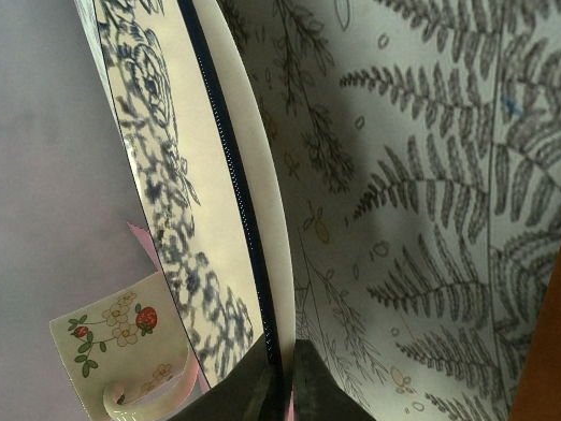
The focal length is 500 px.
<question>Camera view: the cream mug located at 149,336 left or right of the gripper?</question>
<answer>left</answer>
<question>What forward advance puts the fingertips level with the cream mug located at 149,336?</question>
<answer>0.173 m</answer>
